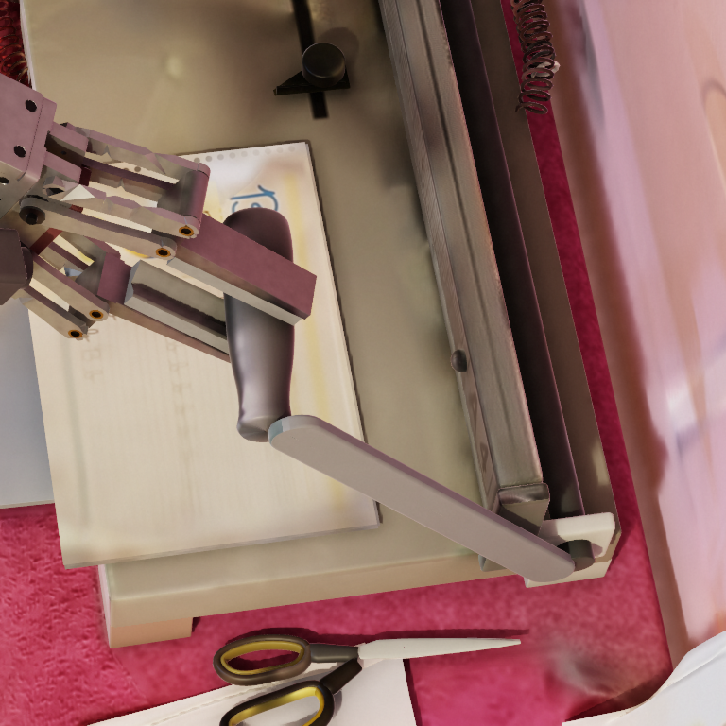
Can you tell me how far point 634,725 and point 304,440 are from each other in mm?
271

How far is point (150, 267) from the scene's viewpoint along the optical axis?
1195 millimetres

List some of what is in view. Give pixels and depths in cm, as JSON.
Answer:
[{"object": "dark coil", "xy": [541, 88], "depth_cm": 145.9}, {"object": "loose spiral coil", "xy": [10, 65], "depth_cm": 152.8}]

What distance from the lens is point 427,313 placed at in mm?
1414

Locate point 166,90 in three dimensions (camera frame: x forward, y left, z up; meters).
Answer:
(1.459, 0.099, 0.138)

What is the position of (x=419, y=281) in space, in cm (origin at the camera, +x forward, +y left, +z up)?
(142.2, -2.8, 4.0)

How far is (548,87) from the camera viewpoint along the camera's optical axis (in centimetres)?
145.4

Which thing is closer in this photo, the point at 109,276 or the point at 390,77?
the point at 109,276

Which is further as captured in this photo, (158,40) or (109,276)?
(158,40)

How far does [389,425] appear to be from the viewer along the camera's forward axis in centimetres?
138.5

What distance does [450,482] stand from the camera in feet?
4.510

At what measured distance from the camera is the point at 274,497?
135.9 cm

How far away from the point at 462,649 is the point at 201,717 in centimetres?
12.9

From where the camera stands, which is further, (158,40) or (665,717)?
(158,40)

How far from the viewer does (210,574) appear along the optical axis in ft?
4.411

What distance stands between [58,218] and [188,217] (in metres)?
0.052

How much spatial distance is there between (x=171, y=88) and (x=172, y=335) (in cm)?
28.9

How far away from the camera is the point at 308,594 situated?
137.0 cm
